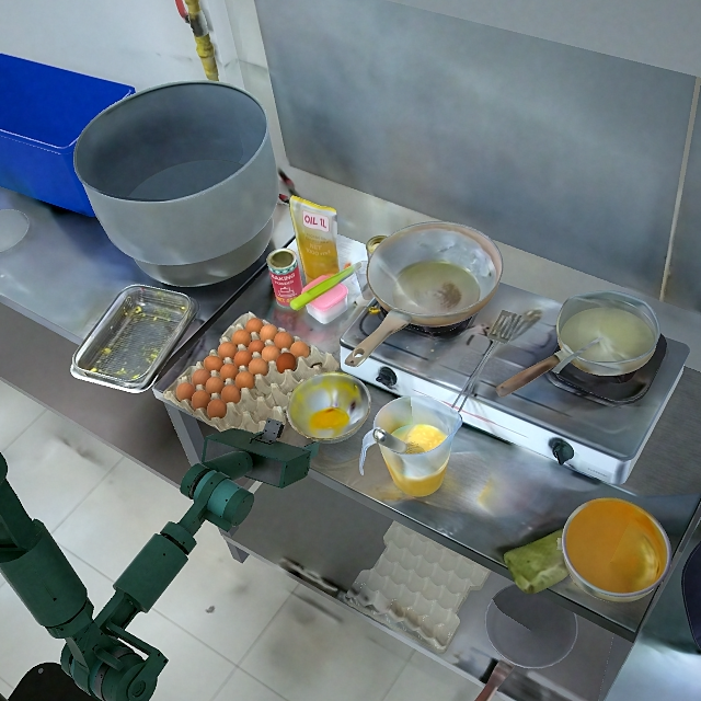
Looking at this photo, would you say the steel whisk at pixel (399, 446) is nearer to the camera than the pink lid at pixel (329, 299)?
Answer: Yes.
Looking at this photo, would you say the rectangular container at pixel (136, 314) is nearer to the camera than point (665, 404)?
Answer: No.
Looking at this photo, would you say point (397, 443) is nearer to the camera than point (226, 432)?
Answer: No.
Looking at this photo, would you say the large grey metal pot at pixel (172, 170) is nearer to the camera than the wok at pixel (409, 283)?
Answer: No.
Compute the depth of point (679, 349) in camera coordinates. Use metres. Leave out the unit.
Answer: 1.97
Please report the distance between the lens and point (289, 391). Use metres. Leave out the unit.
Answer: 2.16
